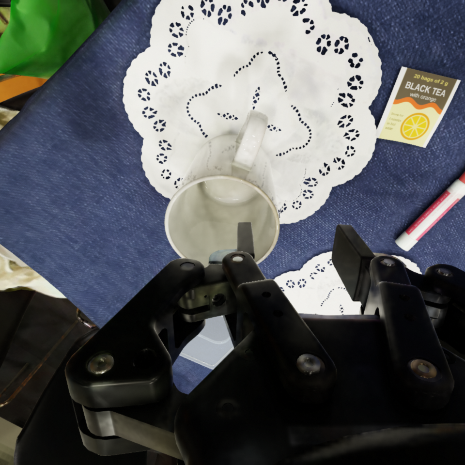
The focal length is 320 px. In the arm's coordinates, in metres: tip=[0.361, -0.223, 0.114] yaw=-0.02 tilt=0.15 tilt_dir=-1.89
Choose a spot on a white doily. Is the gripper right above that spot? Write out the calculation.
White doily: pixel (252, 35)
Spot straight below the gripper: (274, 135)
Gap right in the picture ≈ -0.027 m
Gap up in the picture ≈ 0.087 m
Picture right, in the arm's axes = (cos(yaw), sin(yaw)) = (cos(-0.02), sin(-0.02)) = (1.000, -0.020)
Picture up, in the arm's axes = (-sin(yaw), cos(yaw)) = (0.020, 1.000)
Move = gap right × picture right + gap up × picture up = -0.027 × (1.000, -0.020) + 0.087 × (0.020, 1.000) = (-0.025, 0.088) m
New position = tip + move = (0.361, -0.223) + (-0.025, 0.088) = (0.336, -0.135) m
Length of the move = √((-0.025)² + 0.088²) = 0.091 m
Lined up (within 0.02 m)? 0.091 ≥ 0.02, so no
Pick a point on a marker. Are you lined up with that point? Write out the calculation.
Marker: pixel (457, 194)
Spot straight below the gripper: (274, 135)
Gap right in the picture ≈ 0.195 m
Gap up in the picture ≈ -0.050 m
Picture right, in the arm's axes = (cos(yaw), sin(yaw)) = (cos(-0.02), sin(-0.02)) = (1.000, -0.020)
Picture up, in the arm's axes = (-sin(yaw), cos(yaw)) = (0.020, 1.000)
Move = gap right × picture right + gap up × picture up = 0.195 × (1.000, -0.020) + (-0.050) × (0.020, 1.000) = (0.194, -0.054) m
New position = tip + move = (0.361, -0.223) + (0.194, -0.054) = (0.555, -0.277) m
Length of the move = √(0.194² + (-0.054)²) = 0.201 m
Lined up (within 0.02 m)? 0.201 ≥ 0.02, so no
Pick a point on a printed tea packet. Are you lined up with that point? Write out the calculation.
Printed tea packet: pixel (434, 94)
Spot straight below the gripper: (274, 135)
Gap right in the picture ≈ 0.146 m
Gap up in the picture ≈ 0.044 m
Picture right, in the arm's axes = (cos(yaw), sin(yaw)) = (cos(-0.02), sin(-0.02)) = (1.000, -0.020)
Picture up, in the arm's axes = (-sin(yaw), cos(yaw)) = (0.020, 1.000)
Move = gap right × picture right + gap up × picture up = 0.146 × (1.000, -0.020) + 0.044 × (0.020, 1.000) = (0.147, 0.041) m
New position = tip + move = (0.361, -0.223) + (0.147, 0.041) = (0.508, -0.182) m
Length of the move = √(0.147² + 0.041²) = 0.153 m
Lined up (within 0.02 m)? 0.153 ≥ 0.02, so no
